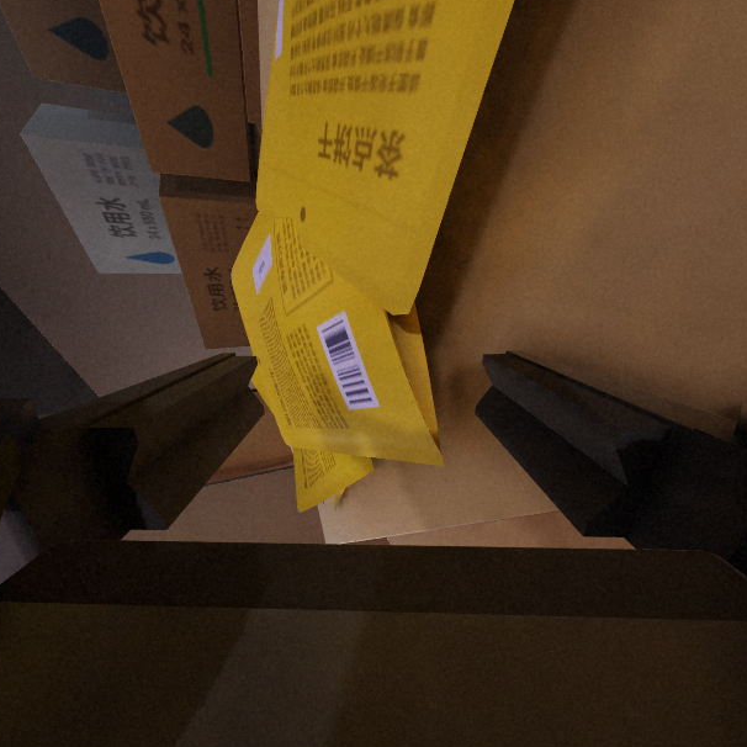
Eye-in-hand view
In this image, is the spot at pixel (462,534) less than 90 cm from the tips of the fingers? Yes.
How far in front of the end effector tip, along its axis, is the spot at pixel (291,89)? 4.4 cm.
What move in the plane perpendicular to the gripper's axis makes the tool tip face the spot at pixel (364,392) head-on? 0.2 cm left, 1.2 cm down.
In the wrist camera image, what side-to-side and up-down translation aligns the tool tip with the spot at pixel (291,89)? 3.2 cm left, 10.4 cm up.
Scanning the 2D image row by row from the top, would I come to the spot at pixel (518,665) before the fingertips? No.
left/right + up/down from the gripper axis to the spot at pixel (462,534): 15.1 cm right, 31.9 cm down.
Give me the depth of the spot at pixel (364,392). 12.9 cm.
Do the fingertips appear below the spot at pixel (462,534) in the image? No.
